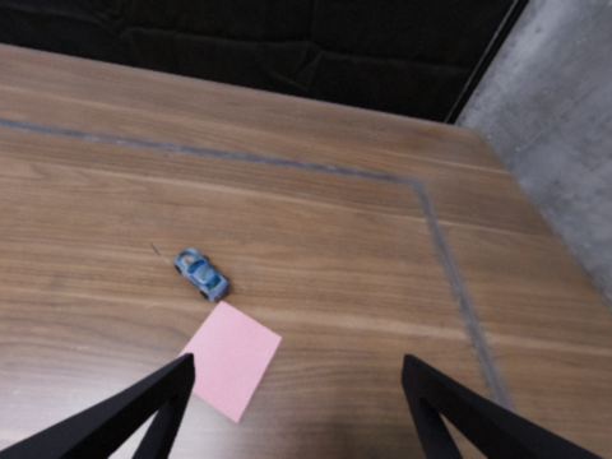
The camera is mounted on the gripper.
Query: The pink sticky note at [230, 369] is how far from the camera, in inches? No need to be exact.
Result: Roughly 9 in from the viewpoint.
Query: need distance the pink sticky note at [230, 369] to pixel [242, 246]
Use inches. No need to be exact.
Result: 5 in
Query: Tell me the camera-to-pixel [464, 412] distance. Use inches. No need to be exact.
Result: It's about 3 in away.
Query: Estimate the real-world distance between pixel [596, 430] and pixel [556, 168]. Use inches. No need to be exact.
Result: About 15 in.
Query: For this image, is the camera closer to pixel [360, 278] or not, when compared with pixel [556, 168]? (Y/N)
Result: Y
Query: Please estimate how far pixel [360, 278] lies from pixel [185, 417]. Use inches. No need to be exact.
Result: ~9 in
